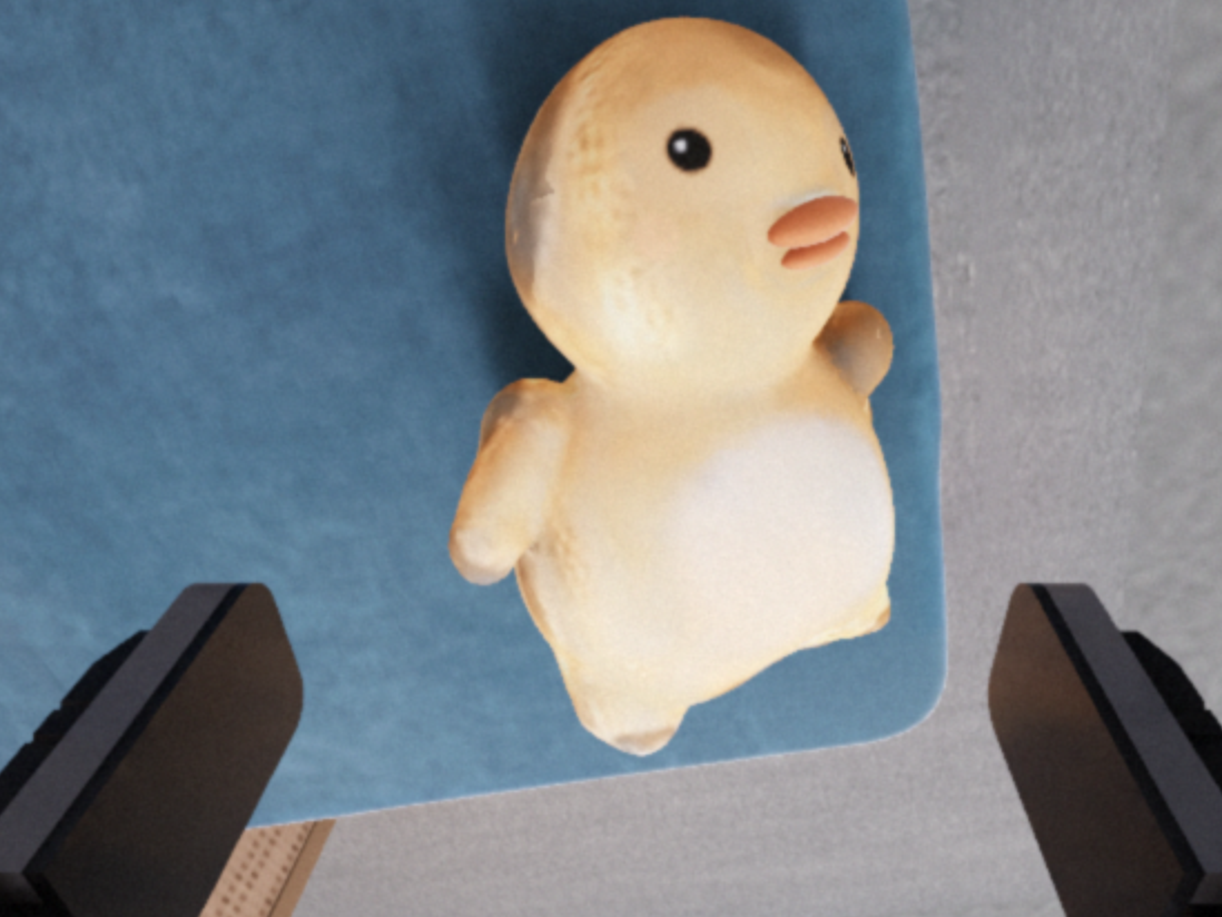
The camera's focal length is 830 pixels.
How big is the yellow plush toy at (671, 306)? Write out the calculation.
Actual size ≈ 19.8 cm
Opposite edges: (671, 17), (671, 738)
Size in the image = 738 − 17 = 721 px
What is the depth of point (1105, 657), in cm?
8.1
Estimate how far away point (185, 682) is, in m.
0.080
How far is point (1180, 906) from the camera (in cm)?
6.4
